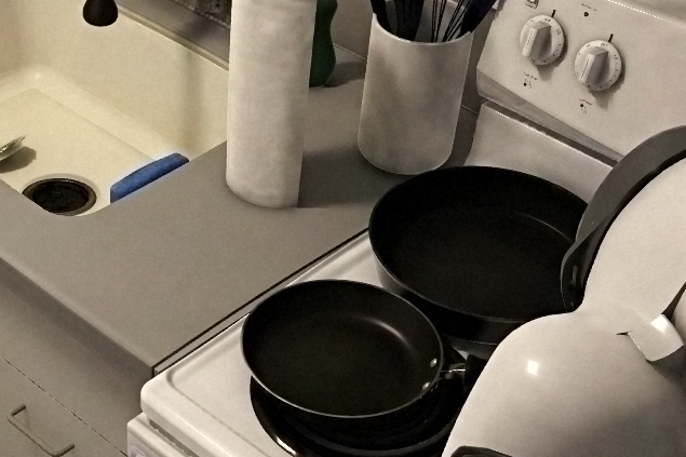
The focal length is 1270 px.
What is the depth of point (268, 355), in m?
1.320
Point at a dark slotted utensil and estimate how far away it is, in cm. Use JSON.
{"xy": [406, 18], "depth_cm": 144.2}
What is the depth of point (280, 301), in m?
1.349
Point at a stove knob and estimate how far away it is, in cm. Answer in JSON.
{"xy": [592, 61], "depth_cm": 134.8}
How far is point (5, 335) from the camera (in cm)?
158.8
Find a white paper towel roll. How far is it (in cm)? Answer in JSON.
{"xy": [270, 162], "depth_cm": 148.4}
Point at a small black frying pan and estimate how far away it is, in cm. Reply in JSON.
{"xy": [317, 366], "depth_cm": 131.0}
